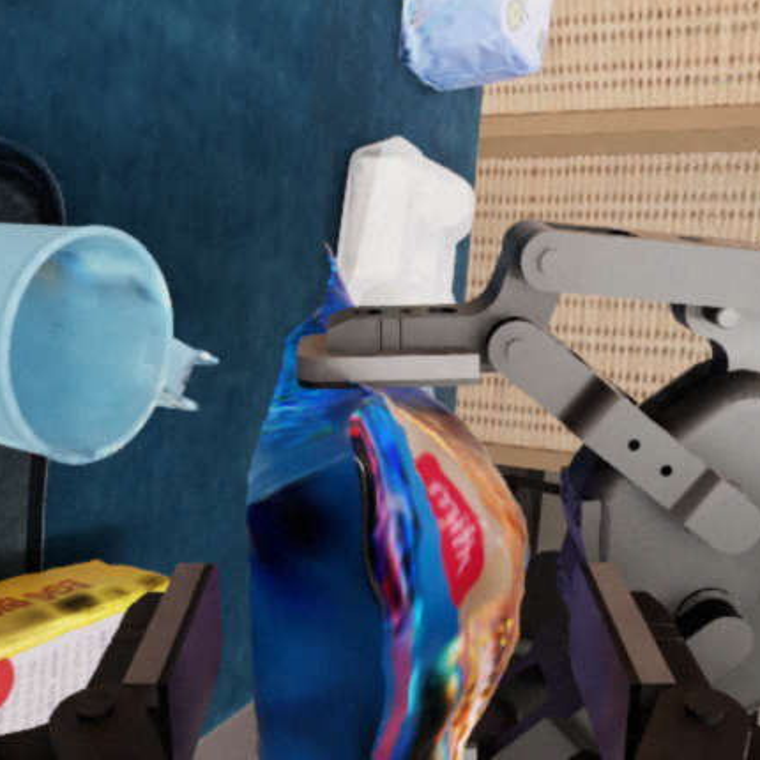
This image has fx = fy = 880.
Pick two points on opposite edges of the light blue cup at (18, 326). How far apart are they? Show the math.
True span ≈ 6.9 cm
Opposite edges: (15, 448), (22, 224)
Span in the image = √((22 − 15)² + (448 − 224)²) = 224 px
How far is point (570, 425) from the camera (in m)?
0.178
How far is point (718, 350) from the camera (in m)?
0.191
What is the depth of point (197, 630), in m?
0.144
